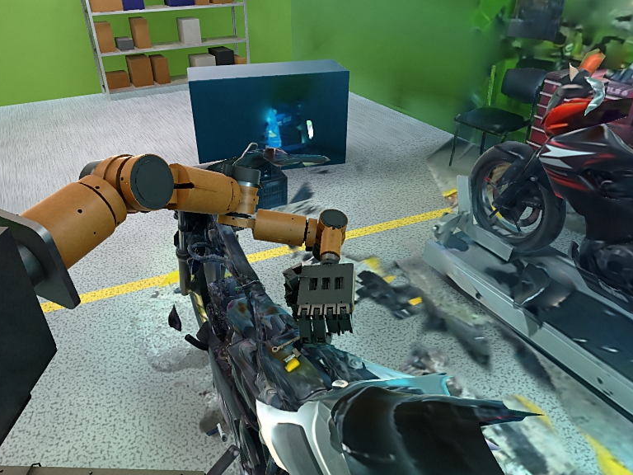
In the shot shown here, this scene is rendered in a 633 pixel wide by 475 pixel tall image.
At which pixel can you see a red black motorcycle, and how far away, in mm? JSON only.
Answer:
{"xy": [621, 202], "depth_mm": 1799}

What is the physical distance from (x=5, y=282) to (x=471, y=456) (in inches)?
28.64

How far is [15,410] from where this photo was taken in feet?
2.403

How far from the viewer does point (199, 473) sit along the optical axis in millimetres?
1219

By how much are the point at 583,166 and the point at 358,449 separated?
1518 mm

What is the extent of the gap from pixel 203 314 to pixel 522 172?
1.636m

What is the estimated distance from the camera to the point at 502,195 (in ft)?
7.651

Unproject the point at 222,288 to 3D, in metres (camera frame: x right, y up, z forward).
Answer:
(-0.303, -0.164, 1.506)

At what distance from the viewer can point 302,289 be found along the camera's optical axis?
108.4cm

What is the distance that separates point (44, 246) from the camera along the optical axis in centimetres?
77.9

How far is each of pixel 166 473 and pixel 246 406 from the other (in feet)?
0.859

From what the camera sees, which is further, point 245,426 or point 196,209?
point 245,426

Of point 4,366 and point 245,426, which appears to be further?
point 245,426

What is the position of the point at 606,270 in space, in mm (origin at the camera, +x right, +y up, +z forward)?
(1161, -131, 1915)

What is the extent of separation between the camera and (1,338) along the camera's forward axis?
2.288 ft

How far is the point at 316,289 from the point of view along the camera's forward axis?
107.4cm

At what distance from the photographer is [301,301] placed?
1059 mm

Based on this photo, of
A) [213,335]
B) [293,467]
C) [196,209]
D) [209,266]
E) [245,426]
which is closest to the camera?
[293,467]
